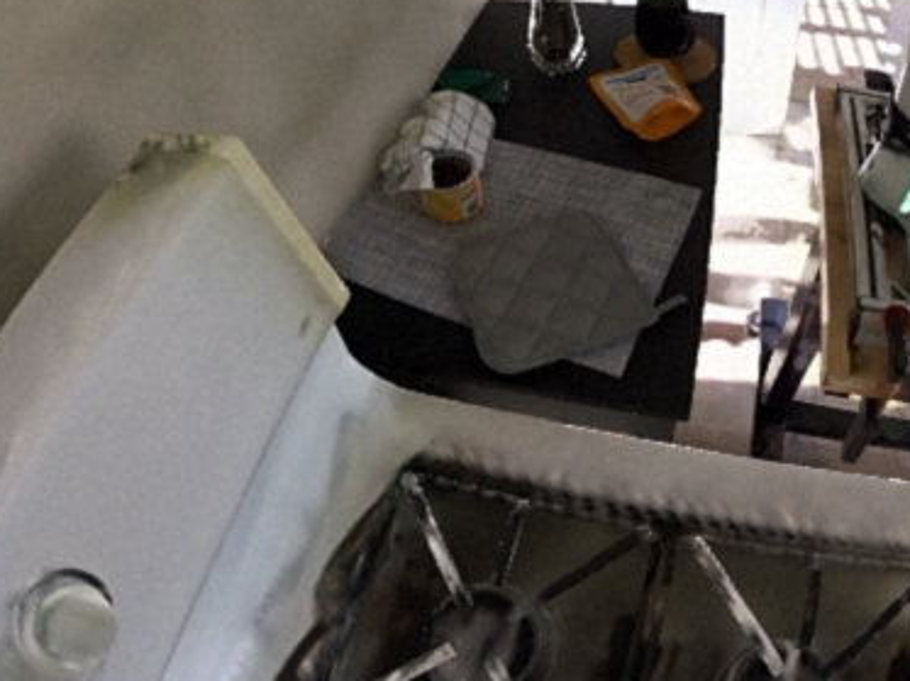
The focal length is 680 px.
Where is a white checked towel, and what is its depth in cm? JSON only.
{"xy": [425, 125], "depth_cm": 95.0}
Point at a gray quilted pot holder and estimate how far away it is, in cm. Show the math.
Location: (511, 301)
Opposite edges: (468, 318), (629, 261)
Apparent span = sqrt((629 - 468)^2 + (318 - 261)^2) = 171 px
Physical span: about 21.3 cm
Depth = focal length * physical span / apparent span = 680 * 21.3 / 171 = 84.7 cm
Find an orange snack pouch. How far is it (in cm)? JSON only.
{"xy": [662, 108], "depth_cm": 97.5}
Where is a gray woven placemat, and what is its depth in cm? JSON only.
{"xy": [398, 245], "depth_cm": 92.0}
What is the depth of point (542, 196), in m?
0.95
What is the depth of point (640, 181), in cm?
94.3
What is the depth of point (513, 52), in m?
1.21
